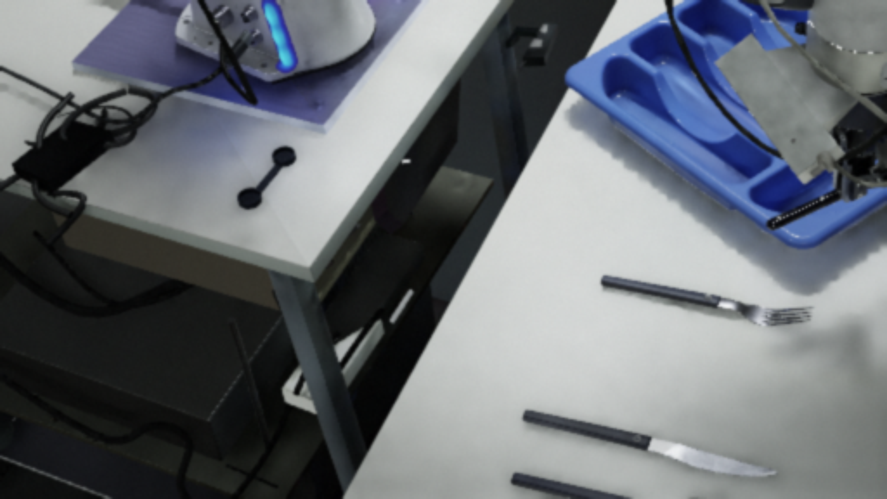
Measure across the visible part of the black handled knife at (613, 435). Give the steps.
Real span ~ 20.9 cm
Edge pixels: (524, 412), (764, 476)
Span in the image = sqrt((764 - 524)**2 + (476 - 412)**2) = 248 px
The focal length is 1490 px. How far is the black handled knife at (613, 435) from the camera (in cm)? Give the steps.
Depth = focal length * real span / span in the image = 1490 * 20.9 / 248 = 125.6 cm
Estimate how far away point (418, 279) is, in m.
2.036
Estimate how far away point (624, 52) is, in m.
1.562
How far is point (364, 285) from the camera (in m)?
2.002
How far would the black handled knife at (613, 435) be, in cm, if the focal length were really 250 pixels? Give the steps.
Depth = focal length * real span / span in the image = 250 * 20.9 / 248 = 21.1 cm
